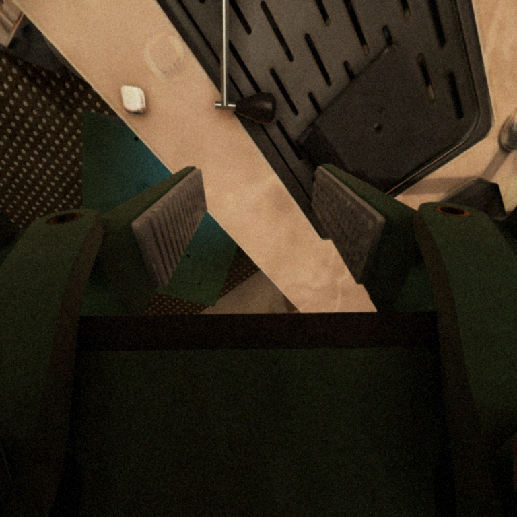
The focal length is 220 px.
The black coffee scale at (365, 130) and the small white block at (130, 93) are 208 millimeters apart.
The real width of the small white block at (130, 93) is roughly 18 millimeters.
